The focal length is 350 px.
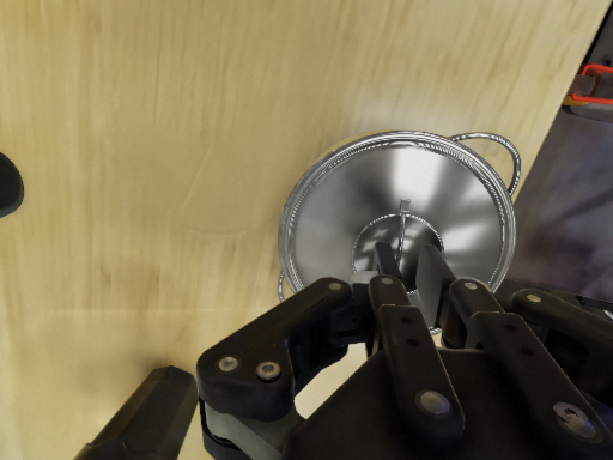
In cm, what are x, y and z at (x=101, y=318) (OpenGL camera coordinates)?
(-17.2, -7.4, -29.3)

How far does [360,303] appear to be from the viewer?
4.65 inches

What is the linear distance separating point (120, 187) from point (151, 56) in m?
0.091

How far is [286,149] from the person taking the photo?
0.227 metres

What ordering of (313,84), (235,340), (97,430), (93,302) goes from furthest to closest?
1. (97,430)
2. (93,302)
3. (313,84)
4. (235,340)

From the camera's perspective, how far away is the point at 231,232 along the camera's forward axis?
25.2cm

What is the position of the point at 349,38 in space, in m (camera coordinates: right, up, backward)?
(0.024, 0.110, -0.200)

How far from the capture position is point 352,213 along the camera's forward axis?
0.561ft

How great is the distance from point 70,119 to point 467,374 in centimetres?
27.0

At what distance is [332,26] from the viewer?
0.199m

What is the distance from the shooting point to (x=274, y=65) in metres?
0.209

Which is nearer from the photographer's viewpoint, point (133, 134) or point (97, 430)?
point (133, 134)

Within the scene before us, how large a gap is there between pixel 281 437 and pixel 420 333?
0.135ft

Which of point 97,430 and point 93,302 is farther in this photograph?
point 97,430

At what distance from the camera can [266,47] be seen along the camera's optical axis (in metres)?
0.206

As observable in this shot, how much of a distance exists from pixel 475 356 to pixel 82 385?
0.362 metres

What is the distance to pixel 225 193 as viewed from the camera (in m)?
0.242

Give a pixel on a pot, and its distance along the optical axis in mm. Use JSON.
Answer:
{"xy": [280, 291], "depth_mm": 216}
